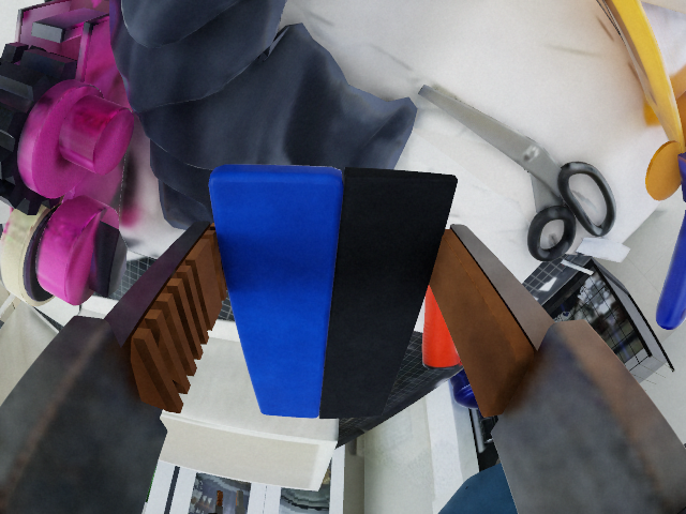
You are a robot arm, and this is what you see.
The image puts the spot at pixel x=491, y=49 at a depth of 15.3 centimetres.
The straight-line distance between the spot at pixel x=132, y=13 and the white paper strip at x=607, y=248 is 36.3 centimetres.
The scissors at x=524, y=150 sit 18.7 centimetres from the camera.
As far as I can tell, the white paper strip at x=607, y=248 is 23.7 centimetres from the camera.
